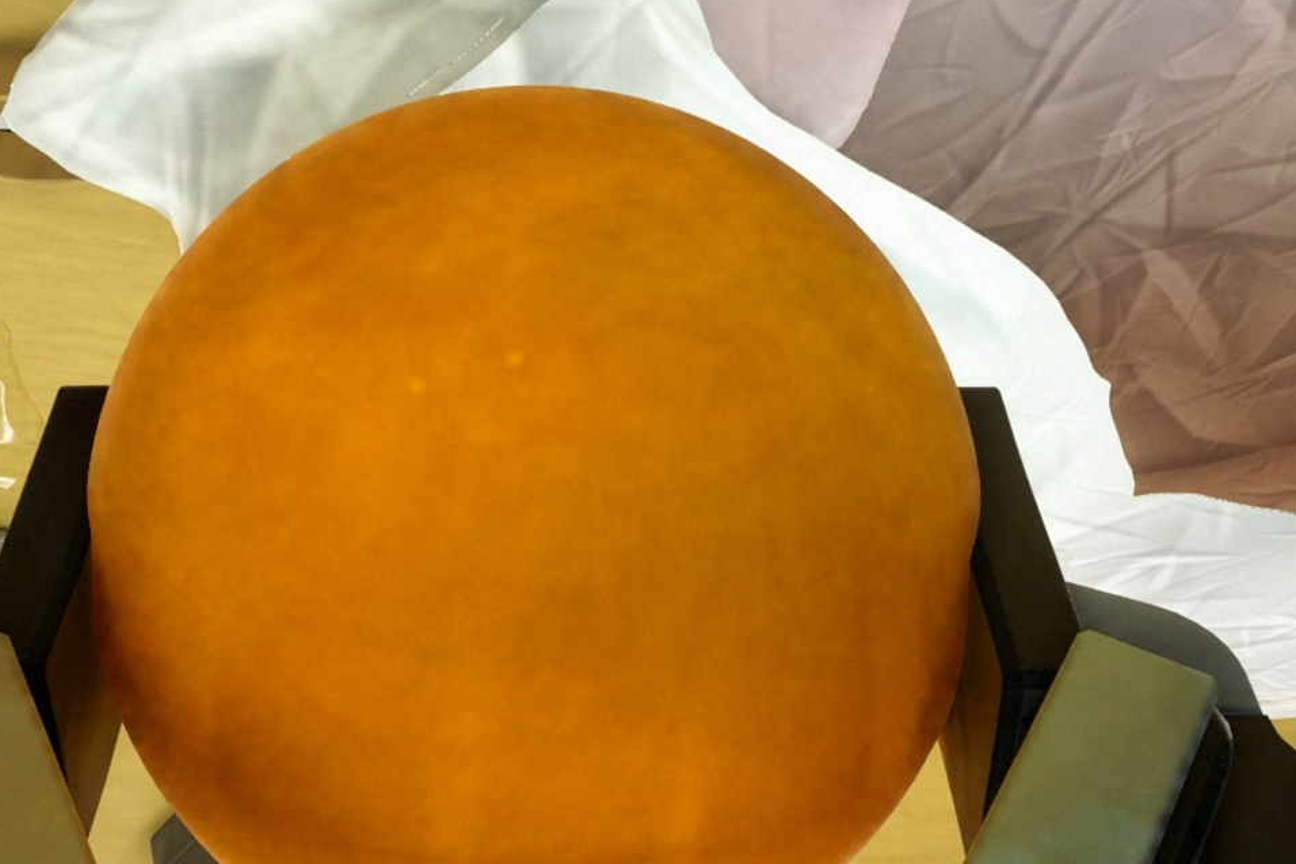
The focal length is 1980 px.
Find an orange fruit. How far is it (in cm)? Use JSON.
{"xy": [419, 442], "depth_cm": 13.2}
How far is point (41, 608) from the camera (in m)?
0.145
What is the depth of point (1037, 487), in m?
0.304
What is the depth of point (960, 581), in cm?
14.9
